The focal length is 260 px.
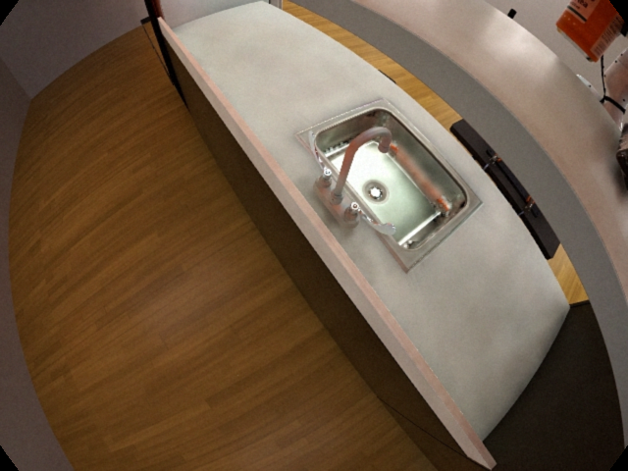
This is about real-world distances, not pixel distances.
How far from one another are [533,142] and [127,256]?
72.41 inches

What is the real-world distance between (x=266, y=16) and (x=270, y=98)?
752mm

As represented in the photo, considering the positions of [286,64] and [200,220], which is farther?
[200,220]

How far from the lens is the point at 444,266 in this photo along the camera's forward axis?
591 millimetres

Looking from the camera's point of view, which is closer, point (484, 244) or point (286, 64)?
point (484, 244)

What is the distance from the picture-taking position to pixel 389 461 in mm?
1061

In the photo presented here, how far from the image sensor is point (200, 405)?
1119 mm

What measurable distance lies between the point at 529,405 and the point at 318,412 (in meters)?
1.055

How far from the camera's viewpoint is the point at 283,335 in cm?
130.5

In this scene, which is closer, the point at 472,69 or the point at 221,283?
the point at 472,69

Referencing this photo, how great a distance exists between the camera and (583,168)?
0.082 m

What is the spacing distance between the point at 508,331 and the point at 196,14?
1.975 m

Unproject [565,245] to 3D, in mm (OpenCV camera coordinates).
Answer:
(134, 5, 92)

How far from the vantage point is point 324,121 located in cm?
71.9

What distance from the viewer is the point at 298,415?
115.2cm

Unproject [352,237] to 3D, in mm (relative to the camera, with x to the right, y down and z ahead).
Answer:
(90, 6, 599)

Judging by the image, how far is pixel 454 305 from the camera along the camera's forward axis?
1.828 feet
